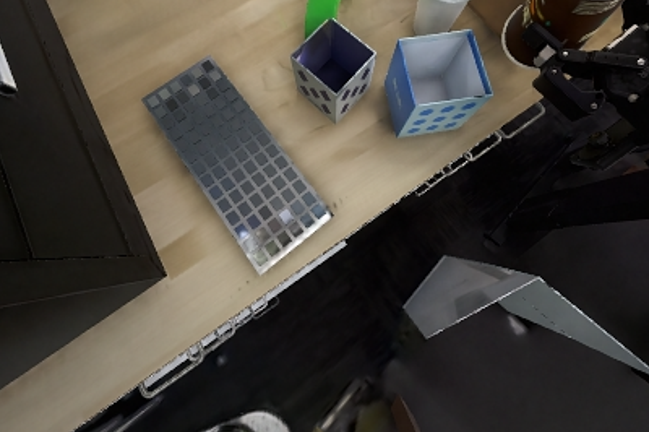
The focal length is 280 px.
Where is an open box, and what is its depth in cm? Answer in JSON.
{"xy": [330, 69], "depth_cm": 42.6}
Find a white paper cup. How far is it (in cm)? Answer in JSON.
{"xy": [442, 13], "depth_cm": 38.1}
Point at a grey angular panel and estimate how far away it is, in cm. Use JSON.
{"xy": [451, 299], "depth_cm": 89.7}
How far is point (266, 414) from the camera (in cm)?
104.8
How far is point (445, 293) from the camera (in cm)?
95.8
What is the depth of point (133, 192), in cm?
38.5
